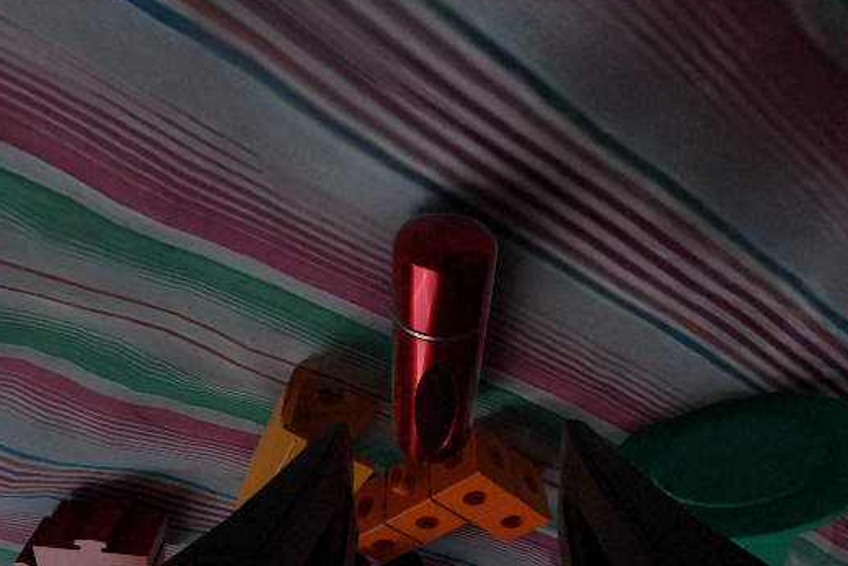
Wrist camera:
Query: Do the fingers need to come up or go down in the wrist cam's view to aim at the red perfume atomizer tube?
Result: Up
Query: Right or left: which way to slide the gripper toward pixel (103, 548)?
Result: Left
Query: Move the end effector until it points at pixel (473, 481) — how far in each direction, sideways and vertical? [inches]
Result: 0.3 in to the right, 1.9 in down
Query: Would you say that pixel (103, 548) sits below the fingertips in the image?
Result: Yes
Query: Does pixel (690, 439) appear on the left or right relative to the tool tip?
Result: Right
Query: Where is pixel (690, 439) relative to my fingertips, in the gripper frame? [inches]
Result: 3.0 in to the right, 1.6 in down, 1.7 in forward
